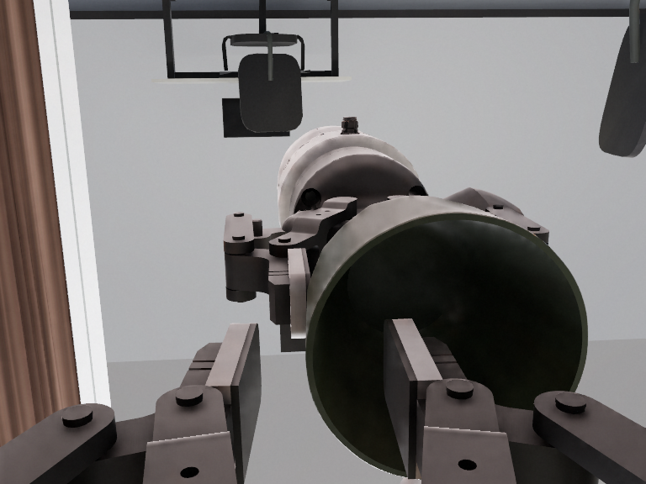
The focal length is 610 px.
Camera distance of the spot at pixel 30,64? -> 101.5 cm
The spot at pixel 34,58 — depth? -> 101.9 cm
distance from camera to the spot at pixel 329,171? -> 30.4 cm
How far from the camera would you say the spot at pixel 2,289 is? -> 100.7 cm
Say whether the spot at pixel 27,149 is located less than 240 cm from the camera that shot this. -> yes
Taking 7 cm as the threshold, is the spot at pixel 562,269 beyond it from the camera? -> yes
